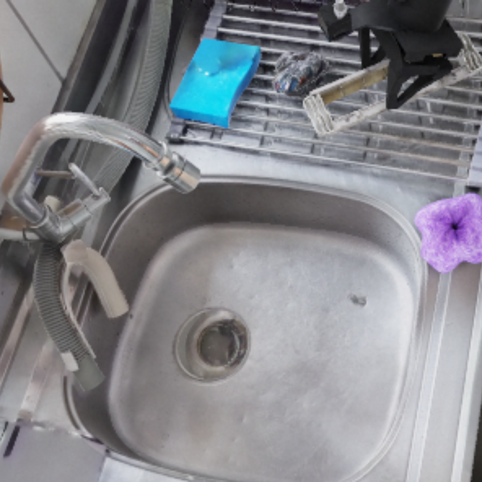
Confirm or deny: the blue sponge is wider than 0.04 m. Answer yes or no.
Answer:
Yes
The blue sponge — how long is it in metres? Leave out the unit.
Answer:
0.108
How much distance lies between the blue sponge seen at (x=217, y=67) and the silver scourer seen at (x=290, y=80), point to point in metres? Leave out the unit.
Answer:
0.113
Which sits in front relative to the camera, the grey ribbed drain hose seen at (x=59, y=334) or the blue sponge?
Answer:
grey ribbed drain hose
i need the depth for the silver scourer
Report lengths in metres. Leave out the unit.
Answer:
0.915
